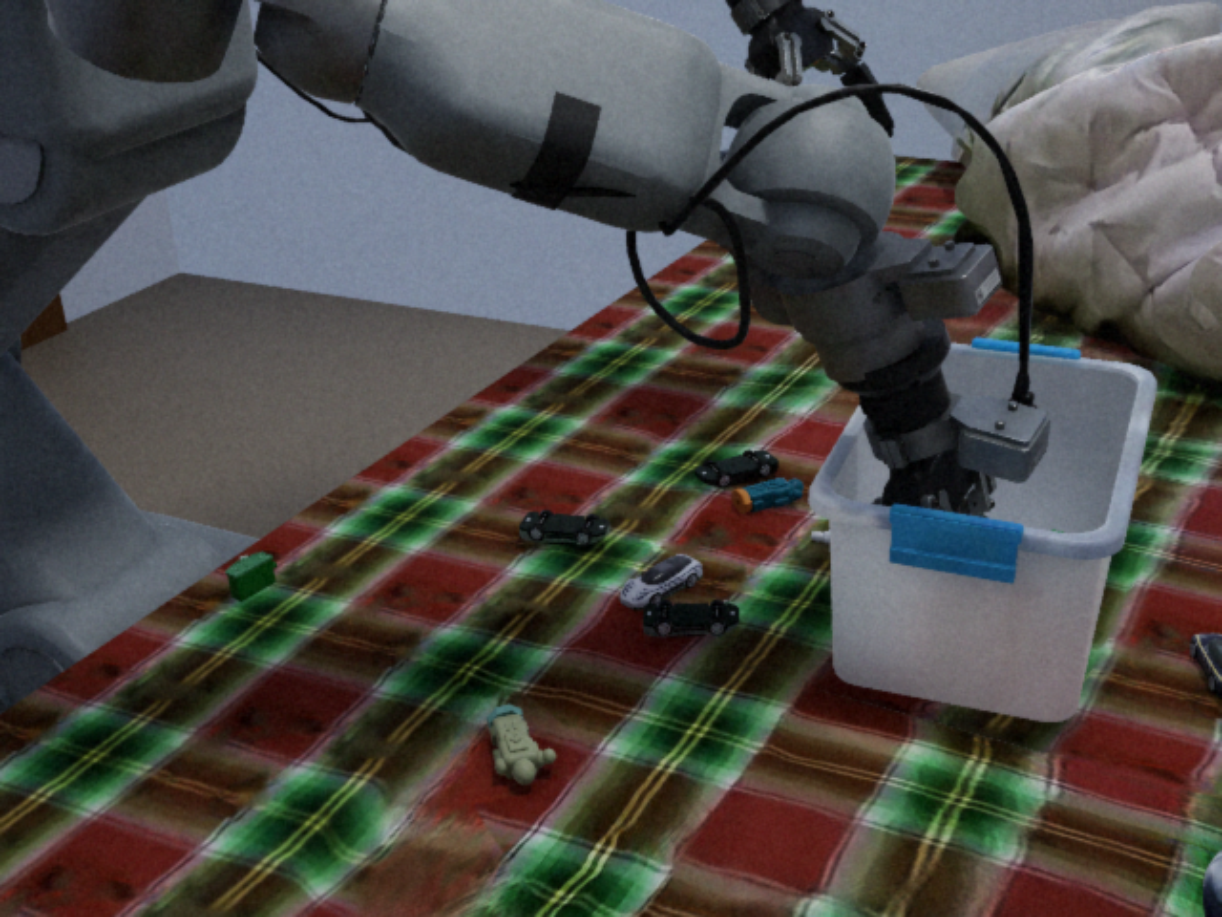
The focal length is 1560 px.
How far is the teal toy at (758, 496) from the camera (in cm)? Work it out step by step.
Physical size ≈ 5.5 cm
Opposite edges: (733, 503), (803, 486)
Apparent size = √((803 - 733)² + (503 - 486)²) = 72 px
Depth = focal length · physical size / apparent size = 1560 · 5.5 / 72 = 119.2 cm
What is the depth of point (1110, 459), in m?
1.065
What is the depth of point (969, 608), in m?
0.891
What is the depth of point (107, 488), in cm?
147.1
